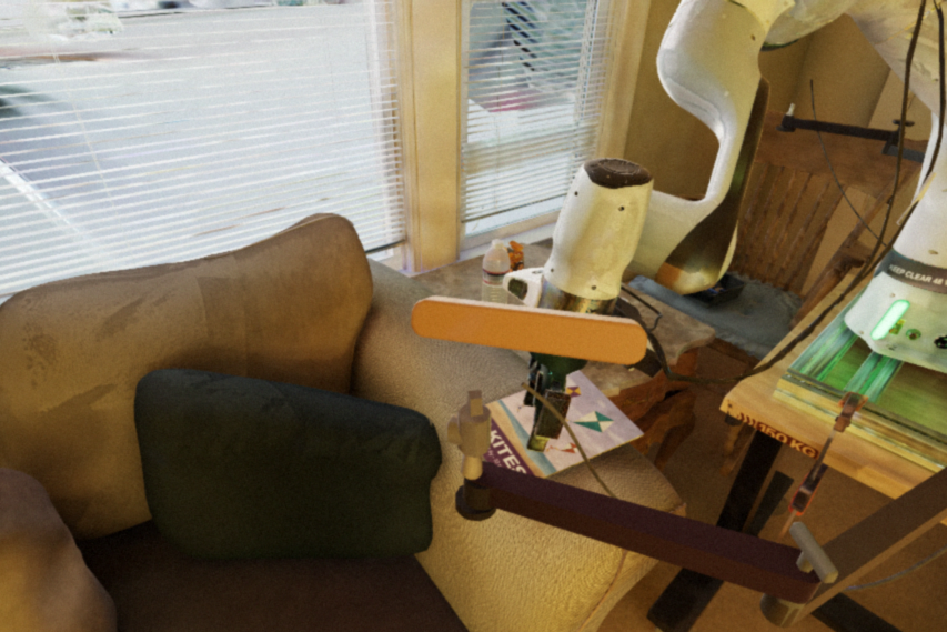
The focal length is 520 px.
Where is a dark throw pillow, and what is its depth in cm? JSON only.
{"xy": [321, 489], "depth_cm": 74.4}
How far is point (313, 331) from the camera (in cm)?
95.4
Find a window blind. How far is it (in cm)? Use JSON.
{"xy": [535, 141], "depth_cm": 162.5}
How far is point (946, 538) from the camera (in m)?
1.422
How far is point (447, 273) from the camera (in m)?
1.483
